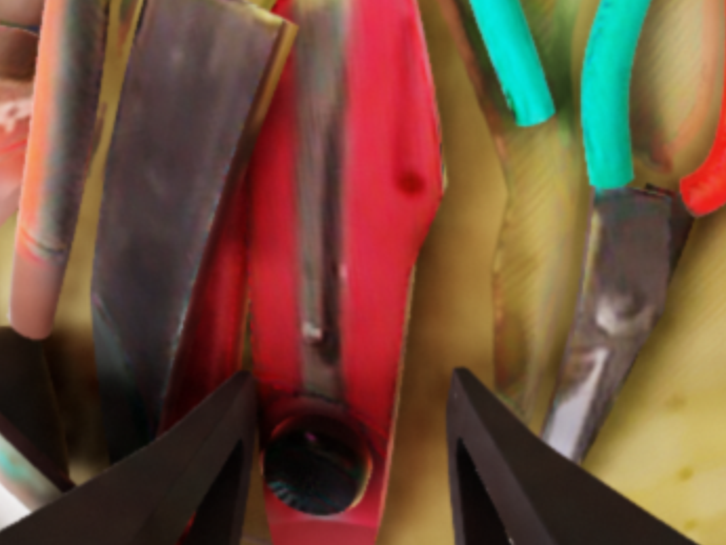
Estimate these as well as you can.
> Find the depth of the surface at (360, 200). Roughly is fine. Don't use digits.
Nine centimetres
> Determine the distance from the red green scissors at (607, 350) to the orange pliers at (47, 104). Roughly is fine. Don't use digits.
Twelve centimetres
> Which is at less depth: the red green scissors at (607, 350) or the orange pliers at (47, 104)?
The orange pliers
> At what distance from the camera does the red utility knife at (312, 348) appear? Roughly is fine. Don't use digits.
Eleven centimetres
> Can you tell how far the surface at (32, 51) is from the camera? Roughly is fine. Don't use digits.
Nine centimetres
